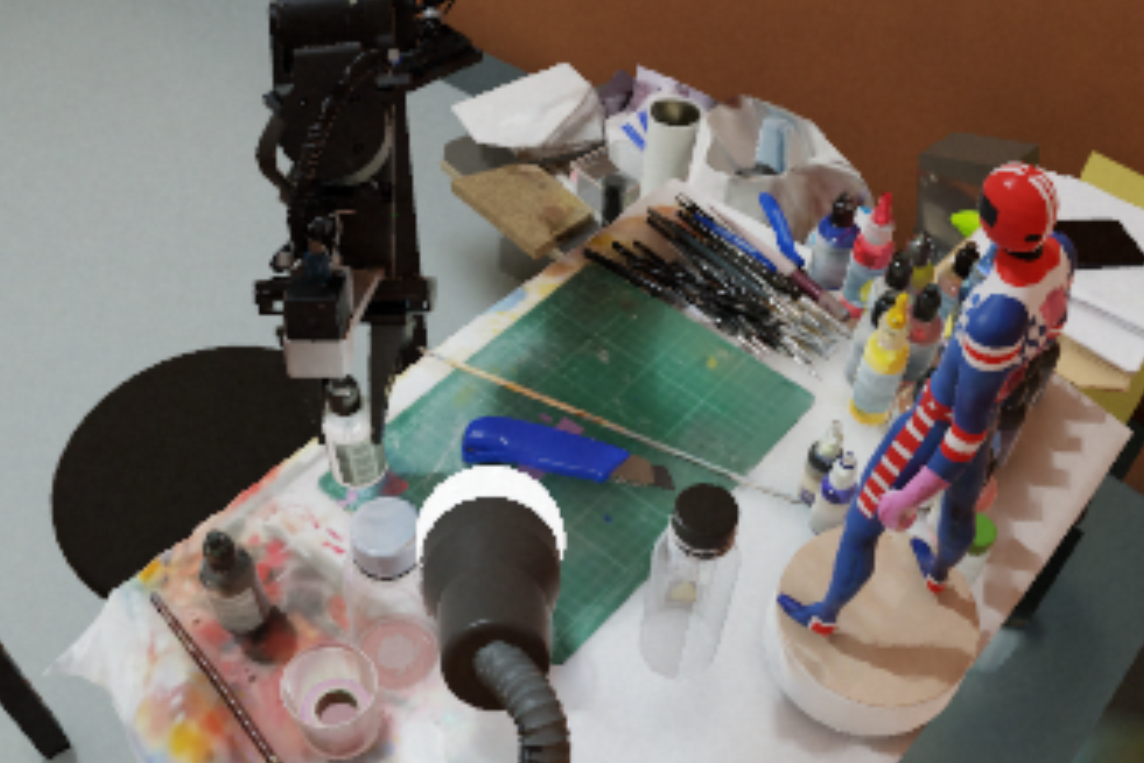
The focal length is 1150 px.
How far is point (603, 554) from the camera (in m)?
0.747
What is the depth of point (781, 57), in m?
1.693
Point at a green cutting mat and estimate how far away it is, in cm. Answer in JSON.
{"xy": [641, 383], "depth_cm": 83.9}
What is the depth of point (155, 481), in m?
1.198
